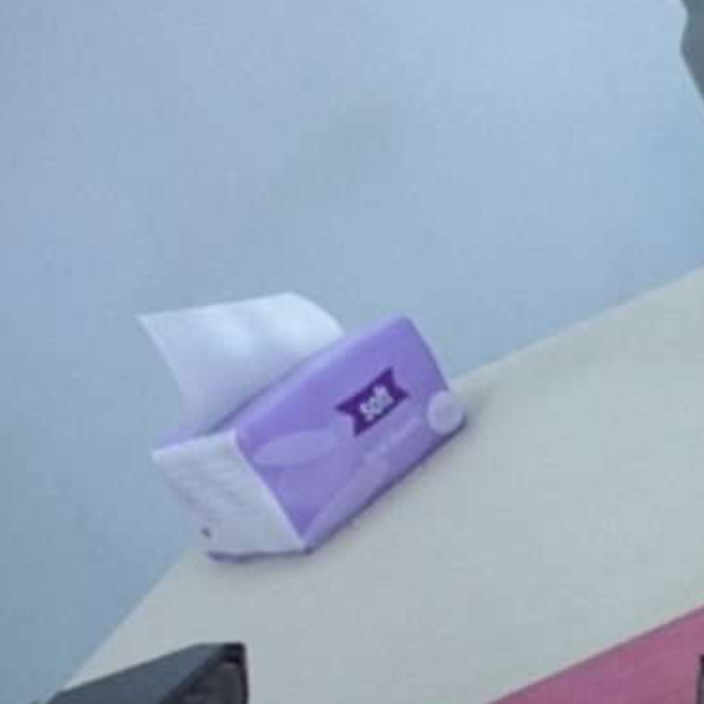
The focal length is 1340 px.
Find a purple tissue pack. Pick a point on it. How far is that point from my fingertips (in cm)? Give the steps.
Where the fingertips would meet: at (473, 680), depth ≈ 10.4 cm
Purple tissue pack: at (289, 414), depth ≈ 59.2 cm
Ahead = object depth - fingertip depth = 59.2 - 10.4 = 48.8 cm
Right of the fingertips ≈ -9.6 cm
Down from the fingertips ≈ 0.8 cm
Straight-line distance = √(ahead² + right² + down²) = √(48.8² + (-9.6)² + 0.8²) = 49.7 cm
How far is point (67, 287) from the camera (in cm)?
121.8
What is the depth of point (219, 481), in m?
0.599
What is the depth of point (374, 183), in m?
1.006
